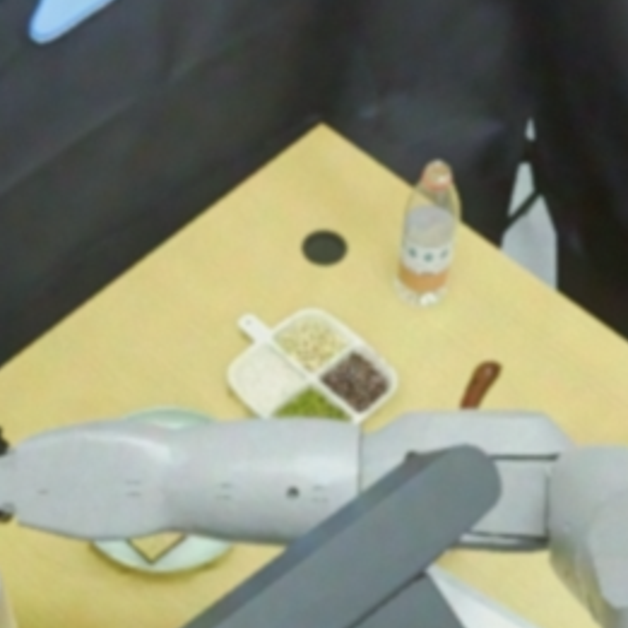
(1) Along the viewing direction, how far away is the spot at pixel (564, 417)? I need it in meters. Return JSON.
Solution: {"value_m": 1.90}
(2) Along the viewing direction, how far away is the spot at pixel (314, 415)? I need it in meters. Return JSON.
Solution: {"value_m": 1.87}
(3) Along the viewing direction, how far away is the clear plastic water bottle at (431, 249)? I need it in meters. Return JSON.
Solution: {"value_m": 1.89}
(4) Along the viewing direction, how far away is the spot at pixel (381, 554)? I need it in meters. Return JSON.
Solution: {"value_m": 0.64}
